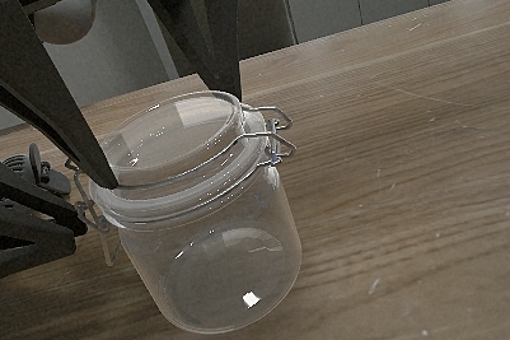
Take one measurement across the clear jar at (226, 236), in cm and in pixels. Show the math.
Real span ~ 10.9 cm
Edges: (147, 107), (271, 310)
Span in the image = sqrt((271 - 147)**2 + (310 - 107)**2) = 238 px
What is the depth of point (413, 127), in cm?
29.3
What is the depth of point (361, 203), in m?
0.243
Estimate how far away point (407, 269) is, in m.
0.196
